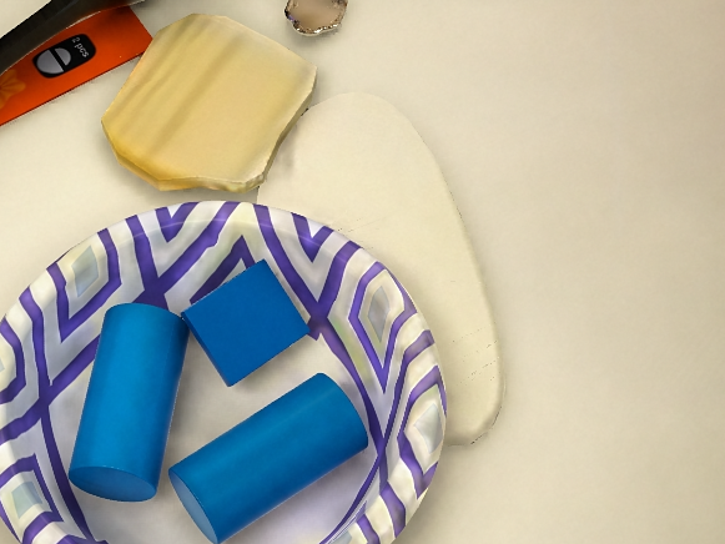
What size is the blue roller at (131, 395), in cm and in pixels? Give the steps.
Actual span ≈ 6.6 cm
Opposite edges: (108, 498), (153, 305)
Span in the image = √((153 - 108)² + (498 - 305)²) = 198 px
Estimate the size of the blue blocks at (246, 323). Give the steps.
Actual span ≈ 3.0 cm
Opposite edges: (221, 284), (269, 359)
Span in the image = √((269 - 221)² + (359 - 284)²) = 89 px
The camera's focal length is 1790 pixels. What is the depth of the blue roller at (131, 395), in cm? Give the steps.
Depth = focal length · actual span / span in the image = 1790 · 6.6 / 198 = 59.7 cm
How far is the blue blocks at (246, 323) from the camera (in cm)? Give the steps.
Depth = focal length · actual span / span in the image = 1790 · 3.0 / 89 = 60.3 cm
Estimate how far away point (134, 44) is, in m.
0.686
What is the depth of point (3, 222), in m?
0.654
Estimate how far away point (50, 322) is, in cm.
59.9
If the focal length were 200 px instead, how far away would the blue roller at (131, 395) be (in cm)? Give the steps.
Depth = focal length · actual span / span in the image = 200 · 6.6 / 198 = 6.7 cm
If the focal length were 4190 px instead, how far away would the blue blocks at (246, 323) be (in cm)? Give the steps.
Depth = focal length · actual span / span in the image = 4190 · 3.0 / 89 = 141.2 cm
